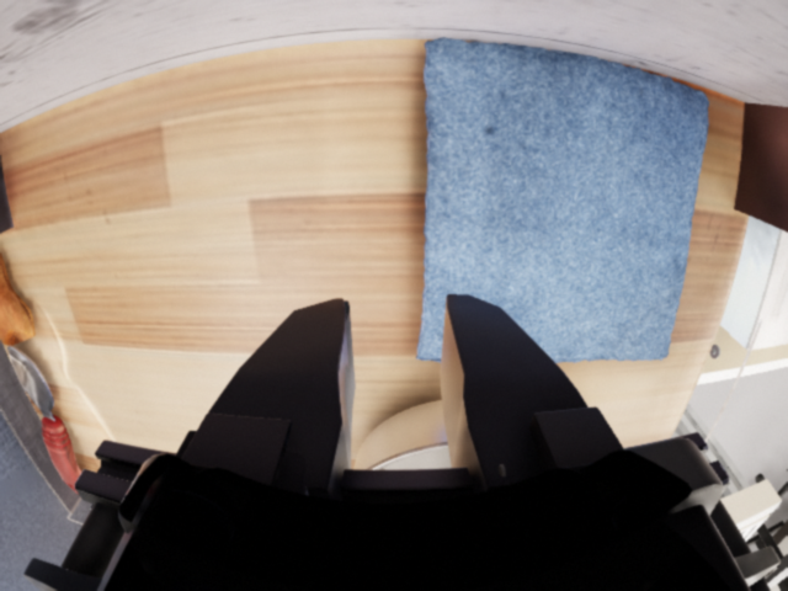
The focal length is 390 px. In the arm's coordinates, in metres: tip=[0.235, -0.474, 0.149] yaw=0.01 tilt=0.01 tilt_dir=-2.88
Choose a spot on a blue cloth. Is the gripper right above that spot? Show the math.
Blue cloth: pixel (550, 180)
Going straight down, the gripper lands at: (398, 269)
Gap right in the image ≈ 0.048 m
Gap up in the image ≈ 0.033 m
Image right, in the arm's axes = (cos(yaw), sin(yaw)) = (cos(0.01), sin(0.01)) = (1.000, 0.010)
Image up, in the arm's axes = (-sin(yaw), cos(yaw)) = (-0.010, 1.000)
Move = gap right * image right + gap up * image up = 0.048 * (1.000, 0.010) + 0.033 * (-0.010, 1.000) = (0.048, 0.033) m
New position = tip + move = (0.235, -0.474) + (0.048, 0.033) = (0.283, -0.441) m
Distance to move = sqrt(0.048^2 + 0.033^2) = 0.058 m
Lined up (within 0.02 m)? 0.058 >= 0.02, so no
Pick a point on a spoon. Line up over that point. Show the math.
Spoon: pixel (28, 379)
Going straight down, the gripper lands at: (398, 269)
Gap right in the image ≈ -0.223 m
Gap up in the image ≈ -0.067 m
Image right, in the arm's axes = (cos(yaw), sin(yaw)) = (cos(0.01), sin(0.01)) = (1.000, 0.010)
Image up, in the arm's axes = (-sin(yaw), cos(yaw)) = (-0.010, 1.000)
Move = gap right * image right + gap up * image up = -0.223 * (1.000, 0.010) + (-0.067) * (-0.010, 1.000) = (-0.222, -0.069) m
New position = tip + move = (0.235, -0.474) + (-0.222, -0.069) = (0.013, -0.543) m
Distance to move = sqrt((-0.222)^2 + (-0.069)^2) = 0.232 m
Lined up to begin with (within 0.02 m)? 0.232 >= 0.02, so no
